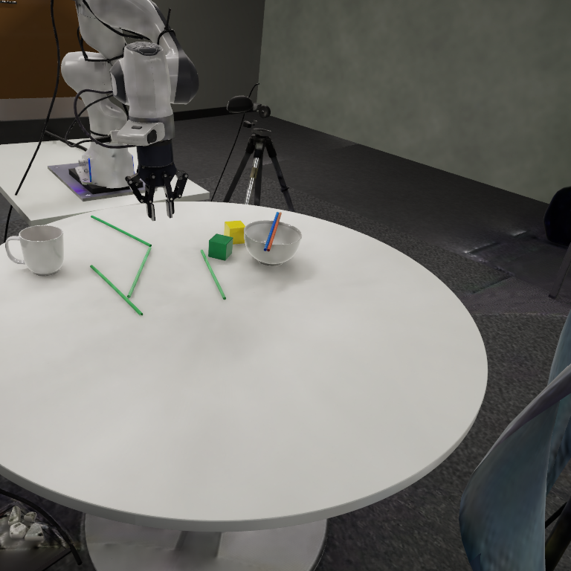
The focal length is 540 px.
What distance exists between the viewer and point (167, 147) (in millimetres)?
1112

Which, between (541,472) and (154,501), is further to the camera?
(154,501)

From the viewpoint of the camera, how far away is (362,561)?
151.5cm

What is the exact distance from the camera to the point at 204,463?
82.8cm

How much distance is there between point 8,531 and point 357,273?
3.887 ft

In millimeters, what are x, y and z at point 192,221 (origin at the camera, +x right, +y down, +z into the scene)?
(-278, -193, 1615)

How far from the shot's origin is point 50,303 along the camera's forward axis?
1155 mm

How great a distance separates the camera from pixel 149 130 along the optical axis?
104.8 centimetres

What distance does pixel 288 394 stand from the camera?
3.242 ft

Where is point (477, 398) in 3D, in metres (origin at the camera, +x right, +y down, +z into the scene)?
(0.372, 0.219, 1.038)

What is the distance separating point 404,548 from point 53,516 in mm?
1014

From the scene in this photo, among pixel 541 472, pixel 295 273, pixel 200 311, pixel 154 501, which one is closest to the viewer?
pixel 541 472

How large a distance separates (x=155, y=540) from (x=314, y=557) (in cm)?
44.4

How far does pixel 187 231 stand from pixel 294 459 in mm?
869

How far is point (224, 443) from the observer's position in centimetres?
86.8

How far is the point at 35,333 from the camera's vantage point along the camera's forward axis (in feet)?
3.48

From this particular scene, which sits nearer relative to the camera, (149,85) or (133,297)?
(149,85)

